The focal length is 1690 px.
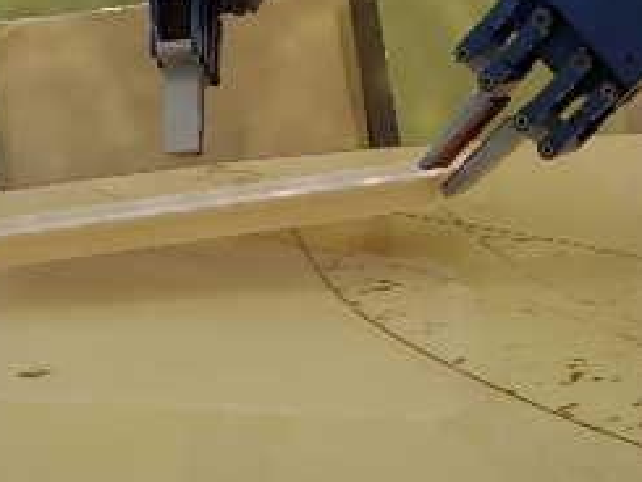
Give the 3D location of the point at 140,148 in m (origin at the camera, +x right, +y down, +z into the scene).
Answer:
(-0.155, -0.080, 1.448)

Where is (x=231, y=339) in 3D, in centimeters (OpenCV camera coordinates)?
(-4.1, 4.6, 78.9)

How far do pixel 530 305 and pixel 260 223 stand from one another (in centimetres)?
14.3

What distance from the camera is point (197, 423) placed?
0.659 m

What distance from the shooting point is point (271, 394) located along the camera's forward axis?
69.2 cm

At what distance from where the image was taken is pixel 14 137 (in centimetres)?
142.6

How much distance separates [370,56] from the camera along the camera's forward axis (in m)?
1.511

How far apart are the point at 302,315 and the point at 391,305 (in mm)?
45

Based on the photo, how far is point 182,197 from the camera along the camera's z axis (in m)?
1.070

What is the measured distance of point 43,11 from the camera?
7.676 feet

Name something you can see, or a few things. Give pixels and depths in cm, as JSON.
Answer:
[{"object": "white tray", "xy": [179, 213], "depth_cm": 85.6}]

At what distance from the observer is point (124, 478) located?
598 mm

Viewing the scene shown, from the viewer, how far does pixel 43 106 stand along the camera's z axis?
143.6 cm
